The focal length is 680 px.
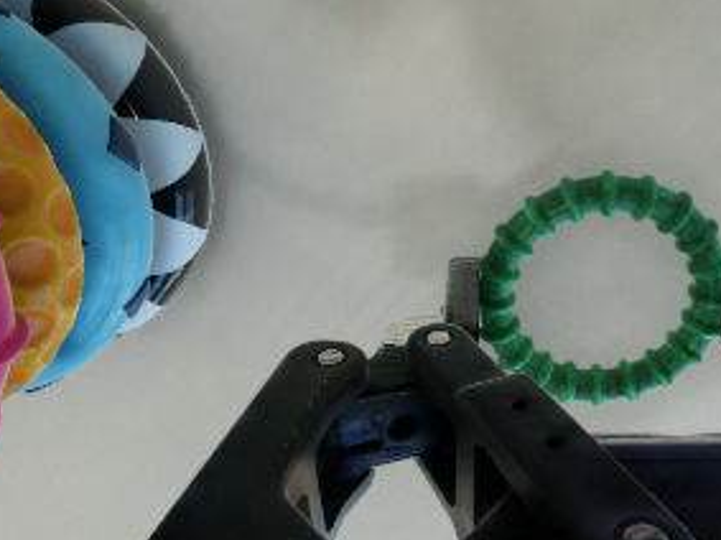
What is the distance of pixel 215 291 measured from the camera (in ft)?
0.713

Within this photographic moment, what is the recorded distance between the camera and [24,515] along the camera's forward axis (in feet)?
0.879

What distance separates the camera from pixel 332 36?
0.180 meters

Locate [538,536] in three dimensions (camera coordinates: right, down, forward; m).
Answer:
(0.023, 0.033, 0.079)

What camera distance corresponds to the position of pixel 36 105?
149mm

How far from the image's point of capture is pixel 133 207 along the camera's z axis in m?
0.162

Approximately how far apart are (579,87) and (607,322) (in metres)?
0.072

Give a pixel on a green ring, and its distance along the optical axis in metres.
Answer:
(602, 385), 0.162 metres

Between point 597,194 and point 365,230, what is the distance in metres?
0.076

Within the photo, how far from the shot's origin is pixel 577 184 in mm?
145

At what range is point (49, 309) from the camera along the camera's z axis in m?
0.145

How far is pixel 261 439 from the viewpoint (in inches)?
3.92

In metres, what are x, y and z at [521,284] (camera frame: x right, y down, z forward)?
(0.051, 0.004, 0.199)
